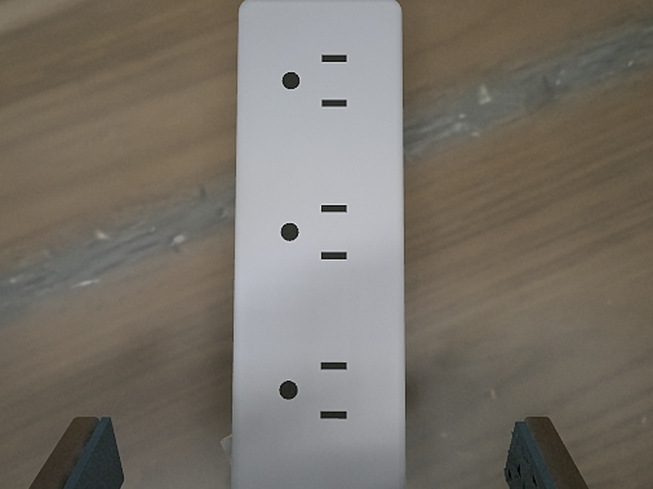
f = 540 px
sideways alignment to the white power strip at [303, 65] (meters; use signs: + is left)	0.003
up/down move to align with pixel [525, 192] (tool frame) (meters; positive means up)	0.035
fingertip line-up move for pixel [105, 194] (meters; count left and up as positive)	(0.077, 0.034)
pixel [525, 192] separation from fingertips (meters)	0.120
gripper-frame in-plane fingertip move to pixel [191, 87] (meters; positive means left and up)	(0.046, 0.069)
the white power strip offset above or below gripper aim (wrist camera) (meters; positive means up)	0.081
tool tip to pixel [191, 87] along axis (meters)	0.107
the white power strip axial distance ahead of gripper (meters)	0.061
